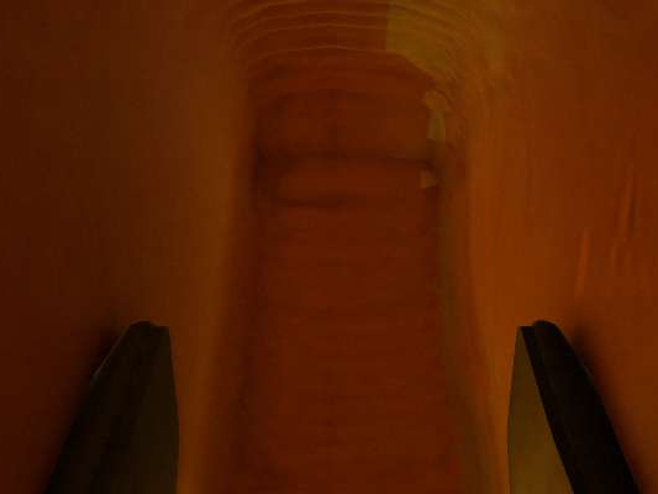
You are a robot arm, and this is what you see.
**Question:** Compute the depth difference, the point at 425,309 minus the point at 605,164.
A. 8 cm
B. 17 cm
**Answer:** A. 8 cm

**Question:** closer one? the point at 38,173 / the point at 246,203
A. the point at 38,173
B. the point at 246,203
**Answer:** A. the point at 38,173

**Question:** Determine whether the point at 190,288 is positioned farther from the camera than the point at 396,90.
A. No
B. Yes
**Answer:** A. No

**Question:** Compute the depth of the point at 431,430 in camera coordinates.
A. 7 cm
B. 13 cm
**Answer:** B. 13 cm

